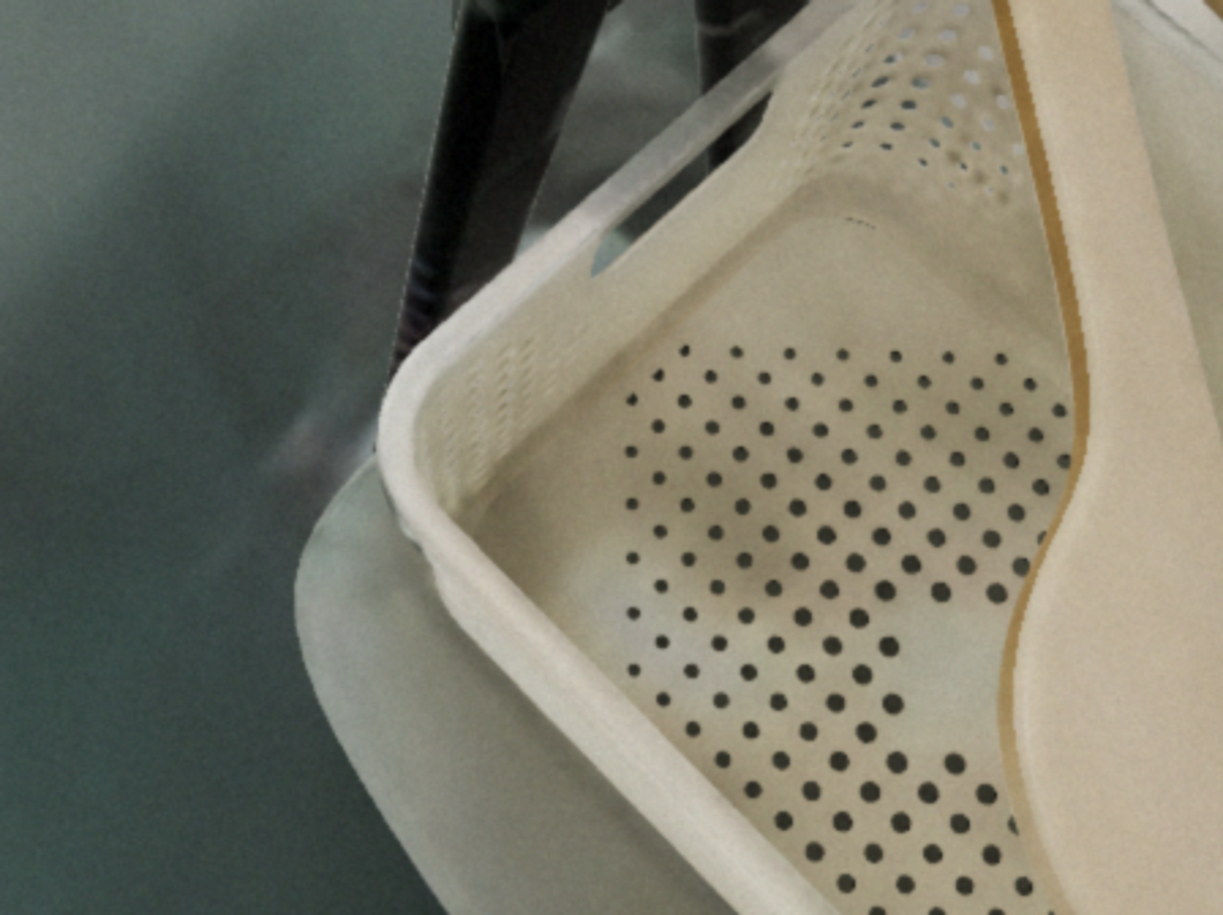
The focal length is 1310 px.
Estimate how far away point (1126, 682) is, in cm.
21.2
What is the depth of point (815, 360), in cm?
48.9
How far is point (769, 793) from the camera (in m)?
0.444
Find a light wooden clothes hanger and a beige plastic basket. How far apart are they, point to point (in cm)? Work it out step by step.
Light wooden clothes hanger: pixel (1197, 742), depth: about 20.9 cm
Beige plastic basket: pixel (676, 284), depth: about 46.5 cm
Gap in the image plane: about 12.0 cm
Depth gap = 46.5 - 20.9 = 25.6 cm
Straight-line distance = sqrt(gap in the image plane^2 + depth gap^2) = sqrt(12.0^2 + 25.6^2) = 28.3 cm
